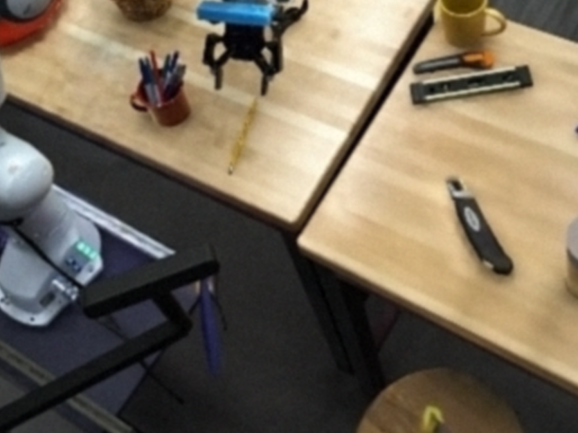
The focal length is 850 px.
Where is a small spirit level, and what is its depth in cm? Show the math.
Position in the image: (485, 82)
Edges: (410, 94), (531, 75)
Apparent size = √((531 - 410)² + (94 - 75)²) = 122 px
Real size ≈ 22.0 cm
Depth = focal length · real size / apparent size = 850 · 22.0 / 122 = 153.3 cm
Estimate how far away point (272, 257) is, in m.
2.494
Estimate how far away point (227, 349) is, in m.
2.363
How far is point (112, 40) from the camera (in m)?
1.815
